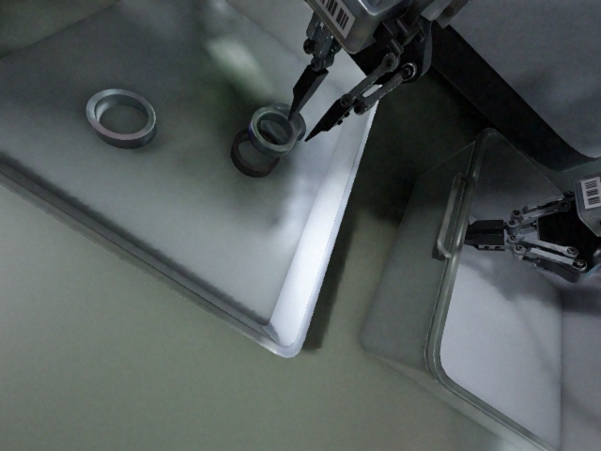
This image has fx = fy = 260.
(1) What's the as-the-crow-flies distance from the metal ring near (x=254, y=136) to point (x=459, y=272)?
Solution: 34.4 cm.
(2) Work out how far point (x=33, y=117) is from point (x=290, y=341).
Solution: 28.6 cm.
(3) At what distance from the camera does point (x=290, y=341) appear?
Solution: 20.9 cm.
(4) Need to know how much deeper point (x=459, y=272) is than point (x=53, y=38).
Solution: 13.9 cm.
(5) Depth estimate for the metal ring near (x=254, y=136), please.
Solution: 27.1 cm.
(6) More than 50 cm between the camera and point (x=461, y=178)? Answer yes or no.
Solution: No.
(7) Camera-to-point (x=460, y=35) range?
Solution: 37.1 cm.
